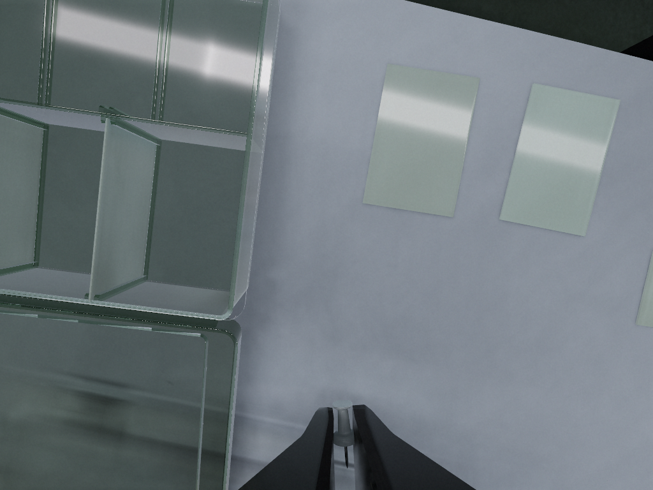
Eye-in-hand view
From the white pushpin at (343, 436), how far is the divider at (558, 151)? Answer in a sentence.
That's roughly 0.150 m.
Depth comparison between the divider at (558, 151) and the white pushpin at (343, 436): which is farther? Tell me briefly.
Looks like the divider.
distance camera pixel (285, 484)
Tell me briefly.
0.085 m.
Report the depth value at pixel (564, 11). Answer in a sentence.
I'd say 0.787 m.
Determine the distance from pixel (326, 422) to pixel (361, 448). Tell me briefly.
Somewhere around 0.017 m.
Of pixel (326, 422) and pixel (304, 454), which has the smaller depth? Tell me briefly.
Pixel (304, 454), by the look of it.
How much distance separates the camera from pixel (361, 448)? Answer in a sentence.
It's 0.107 m away.
